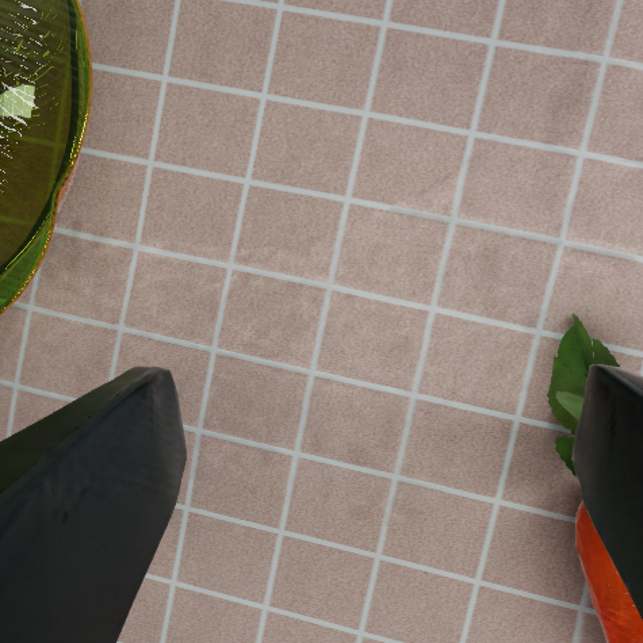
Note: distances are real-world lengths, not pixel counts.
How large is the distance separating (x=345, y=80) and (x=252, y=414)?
6.15 inches

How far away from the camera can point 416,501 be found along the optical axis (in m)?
0.253

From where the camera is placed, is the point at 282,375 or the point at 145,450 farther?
the point at 282,375

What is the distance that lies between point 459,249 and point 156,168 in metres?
0.145

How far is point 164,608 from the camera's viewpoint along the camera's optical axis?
0.277m

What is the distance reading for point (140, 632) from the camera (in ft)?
0.918

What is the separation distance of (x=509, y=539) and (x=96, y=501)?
0.220 meters

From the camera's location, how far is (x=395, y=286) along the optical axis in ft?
0.823

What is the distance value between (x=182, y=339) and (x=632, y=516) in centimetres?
22.0

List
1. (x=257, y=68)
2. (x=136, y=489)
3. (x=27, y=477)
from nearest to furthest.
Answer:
(x=27, y=477) < (x=136, y=489) < (x=257, y=68)

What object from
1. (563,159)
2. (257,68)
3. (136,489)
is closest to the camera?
(136,489)

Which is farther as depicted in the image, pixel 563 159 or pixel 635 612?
pixel 563 159

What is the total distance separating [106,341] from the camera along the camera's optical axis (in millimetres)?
277

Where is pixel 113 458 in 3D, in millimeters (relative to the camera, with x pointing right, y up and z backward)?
(-28, -19, -78)

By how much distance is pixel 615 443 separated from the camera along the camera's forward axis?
84 mm

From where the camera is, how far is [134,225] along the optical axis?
275 millimetres

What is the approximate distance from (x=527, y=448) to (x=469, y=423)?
0.028 metres

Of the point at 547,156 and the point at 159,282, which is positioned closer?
the point at 547,156

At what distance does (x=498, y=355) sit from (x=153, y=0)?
22.5 centimetres

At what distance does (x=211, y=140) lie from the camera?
0.267m

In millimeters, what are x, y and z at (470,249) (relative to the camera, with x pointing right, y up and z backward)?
(65, 31, -244)

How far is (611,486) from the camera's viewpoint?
0.280 feet

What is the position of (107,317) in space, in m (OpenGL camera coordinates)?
(-0.102, 0.001, -0.277)
